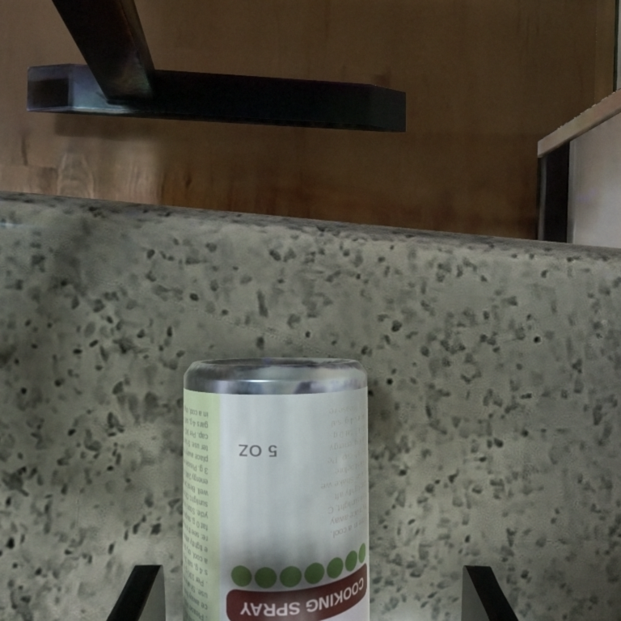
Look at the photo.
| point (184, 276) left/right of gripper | left |
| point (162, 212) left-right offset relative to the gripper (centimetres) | 5 to the left |
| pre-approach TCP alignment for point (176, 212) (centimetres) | 5 to the left, 11 up |
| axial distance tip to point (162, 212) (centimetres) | 4 |
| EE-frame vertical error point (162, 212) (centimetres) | 11 up |
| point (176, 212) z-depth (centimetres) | 19 |
